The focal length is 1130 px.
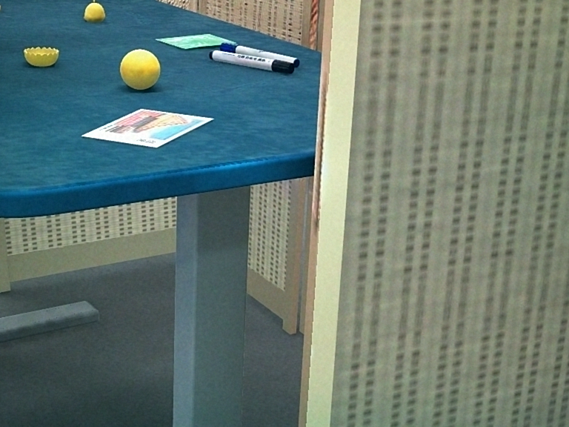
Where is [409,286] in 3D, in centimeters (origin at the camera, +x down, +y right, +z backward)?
(8.3, 14.1, -127.7)

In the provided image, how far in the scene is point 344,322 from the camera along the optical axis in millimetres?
1246

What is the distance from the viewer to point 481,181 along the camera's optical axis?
1.280m

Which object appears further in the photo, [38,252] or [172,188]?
[38,252]

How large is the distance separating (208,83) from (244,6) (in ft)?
3.412

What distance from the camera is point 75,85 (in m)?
1.457

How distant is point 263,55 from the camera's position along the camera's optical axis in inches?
65.15

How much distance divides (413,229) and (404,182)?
5.8cm

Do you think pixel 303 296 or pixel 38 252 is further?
pixel 38 252

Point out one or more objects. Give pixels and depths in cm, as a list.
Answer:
- green square packet [206, 38]: 177.4 cm
- small yellow toy [92, 11]: 190.1 cm
- white marker [262, 64]: 159.8 cm
- yellow round shell [51, 55]: 154.8 cm
- rectangular picture card [171, 126]: 128.0 cm
- yellow ball [138, 70]: 142.5 cm

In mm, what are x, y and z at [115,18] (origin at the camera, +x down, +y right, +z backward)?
(-339, -294, -1960)

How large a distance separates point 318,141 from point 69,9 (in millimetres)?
1008

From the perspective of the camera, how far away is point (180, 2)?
268.6cm

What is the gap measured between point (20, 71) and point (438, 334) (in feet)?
2.174

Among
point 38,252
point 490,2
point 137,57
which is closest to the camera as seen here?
point 490,2

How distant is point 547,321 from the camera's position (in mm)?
1405

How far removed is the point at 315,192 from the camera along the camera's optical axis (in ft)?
3.859

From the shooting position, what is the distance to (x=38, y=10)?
2003 millimetres
